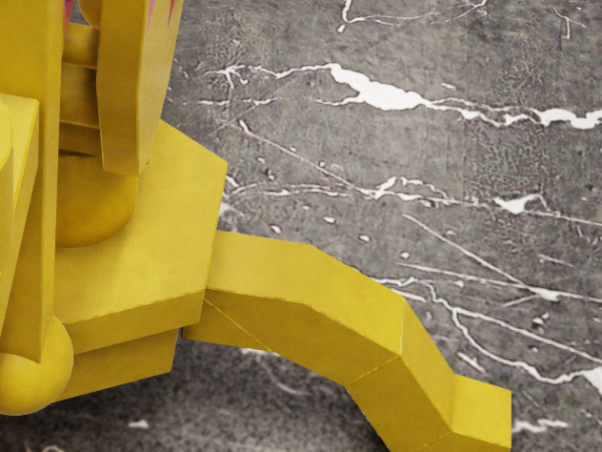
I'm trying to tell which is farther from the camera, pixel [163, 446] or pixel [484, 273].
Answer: pixel [484, 273]
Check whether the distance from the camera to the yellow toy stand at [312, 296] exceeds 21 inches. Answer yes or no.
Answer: No.
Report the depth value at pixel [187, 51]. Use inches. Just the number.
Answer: 16.2
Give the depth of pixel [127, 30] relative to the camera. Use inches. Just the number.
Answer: 7.6
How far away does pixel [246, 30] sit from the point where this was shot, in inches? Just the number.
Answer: 16.6
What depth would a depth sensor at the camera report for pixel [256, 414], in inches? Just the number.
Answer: 13.1
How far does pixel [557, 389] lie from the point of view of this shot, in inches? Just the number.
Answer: 13.8
